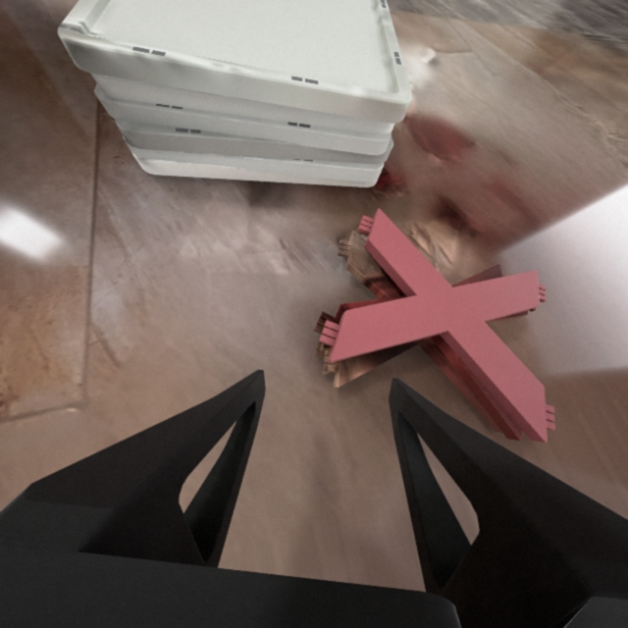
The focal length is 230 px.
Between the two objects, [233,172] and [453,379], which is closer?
[453,379]

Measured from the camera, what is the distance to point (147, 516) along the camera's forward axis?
44 millimetres

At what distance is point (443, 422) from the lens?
67 millimetres

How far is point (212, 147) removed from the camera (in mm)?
228

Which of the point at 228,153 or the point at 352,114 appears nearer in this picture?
the point at 352,114

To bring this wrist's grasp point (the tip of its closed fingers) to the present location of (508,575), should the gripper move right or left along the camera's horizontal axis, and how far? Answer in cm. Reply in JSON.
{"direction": "right", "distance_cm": 2.9}

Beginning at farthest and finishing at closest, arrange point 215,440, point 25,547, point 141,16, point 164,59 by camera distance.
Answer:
point 141,16 > point 164,59 > point 215,440 > point 25,547

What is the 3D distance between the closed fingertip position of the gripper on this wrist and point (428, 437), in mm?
50

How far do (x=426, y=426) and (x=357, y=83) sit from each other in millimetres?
276

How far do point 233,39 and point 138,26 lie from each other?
7.4 centimetres

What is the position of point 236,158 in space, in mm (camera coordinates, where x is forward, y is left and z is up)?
(241, 81, 164)

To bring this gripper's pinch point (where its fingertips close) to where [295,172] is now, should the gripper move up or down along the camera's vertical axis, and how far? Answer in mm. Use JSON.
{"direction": "up", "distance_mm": 195}

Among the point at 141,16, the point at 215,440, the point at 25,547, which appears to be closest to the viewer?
the point at 25,547

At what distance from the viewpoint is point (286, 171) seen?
258 millimetres

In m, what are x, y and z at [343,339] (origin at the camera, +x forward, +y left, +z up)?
(0.169, -0.022, -0.018)

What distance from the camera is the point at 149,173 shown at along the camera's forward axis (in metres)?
0.249

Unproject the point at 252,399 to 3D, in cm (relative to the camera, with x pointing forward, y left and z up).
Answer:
(9.5, 2.5, -3.6)

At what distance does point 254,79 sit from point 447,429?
26.2 centimetres

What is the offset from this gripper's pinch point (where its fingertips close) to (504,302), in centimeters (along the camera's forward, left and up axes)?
(9.1, -16.3, 4.4)

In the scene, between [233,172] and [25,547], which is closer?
[25,547]

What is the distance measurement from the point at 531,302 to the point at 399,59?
0.264 m

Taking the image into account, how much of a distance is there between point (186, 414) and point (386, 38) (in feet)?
1.224

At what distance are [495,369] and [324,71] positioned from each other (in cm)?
29.3

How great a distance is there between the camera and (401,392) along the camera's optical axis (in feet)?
0.304

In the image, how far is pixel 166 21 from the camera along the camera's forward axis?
7.70 inches

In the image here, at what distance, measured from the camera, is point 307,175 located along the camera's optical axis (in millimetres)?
264

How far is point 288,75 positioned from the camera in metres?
0.187
